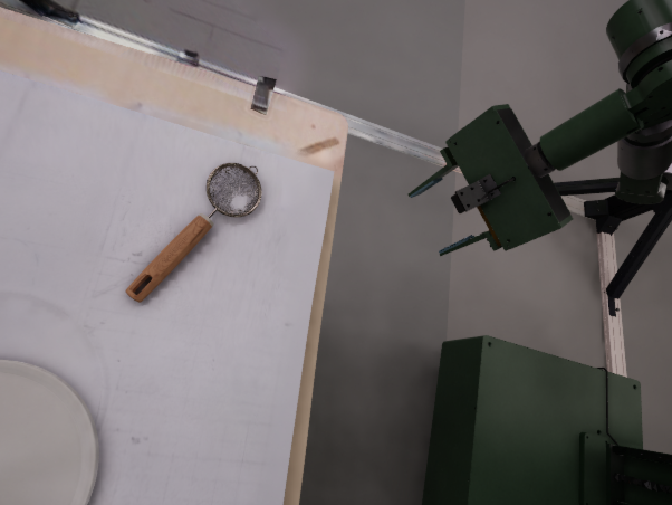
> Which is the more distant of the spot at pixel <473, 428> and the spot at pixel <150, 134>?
The spot at pixel <473, 428>.
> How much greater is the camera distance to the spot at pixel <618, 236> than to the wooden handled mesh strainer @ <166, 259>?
45.7 inches.
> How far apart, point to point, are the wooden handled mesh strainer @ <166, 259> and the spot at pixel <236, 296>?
3.5 inches.
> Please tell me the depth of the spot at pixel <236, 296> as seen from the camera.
19.0 inches.
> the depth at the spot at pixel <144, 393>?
16.8 inches.
